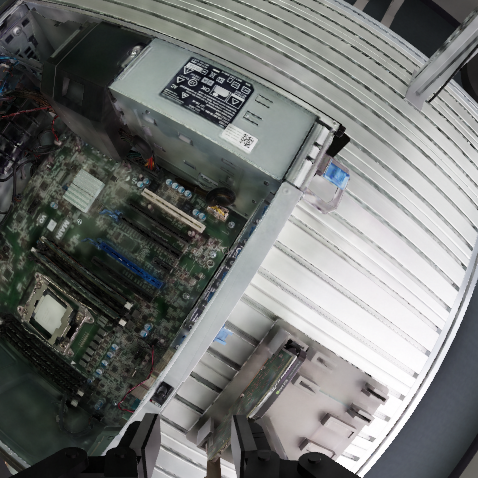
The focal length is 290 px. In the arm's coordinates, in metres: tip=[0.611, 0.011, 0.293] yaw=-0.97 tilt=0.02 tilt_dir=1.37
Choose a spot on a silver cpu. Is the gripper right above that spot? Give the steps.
Silver cpu: at (47, 304)
Going straight down, the gripper lands at: (203, 343)
Offset right in the image ≈ -0.197 m
Offset up in the image ≈ 0.038 m
Image right, in the arm's axes = (cos(yaw), sin(yaw)) = (cos(-0.97), sin(-0.97)) = (0.565, -0.825)
Image up, in the arm's axes = (-sin(yaw), cos(yaw)) = (0.825, 0.565)
Move = offset right × image right + offset up × image up = -0.197 × (0.565, -0.825) + 0.038 × (0.825, 0.565) = (-0.080, 0.184) m
Target = tip + move = (0.611, 0.011) + (-0.080, 0.184) = (0.531, 0.195) m
Length of the move = √((-0.080)² + 0.184²) = 0.201 m
Lined up (within 0.02 m)? 0.201 ≥ 0.02, so no
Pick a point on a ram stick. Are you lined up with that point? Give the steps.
Ram stick: at (70, 262)
Going straight down, the gripper lands at: (203, 343)
Offset right in the image ≈ -0.154 m
Offset up in the image ≈ 0.092 m
Image right, in the arm's axes = (cos(yaw), sin(yaw)) = (cos(-0.97), sin(-0.97)) = (0.565, -0.825)
Image up, in the arm's axes = (-sin(yaw), cos(yaw)) = (0.825, 0.565)
Move = offset right × image right + offset up × image up = -0.154 × (0.565, -0.825) + 0.092 × (0.825, 0.565) = (-0.011, 0.179) m
Target = tip + move = (0.611, 0.011) + (-0.011, 0.179) = (0.600, 0.190) m
Length of the move = √((-0.011)² + 0.179²) = 0.179 m
Lined up (within 0.02 m)? 0.179 ≥ 0.02, so no
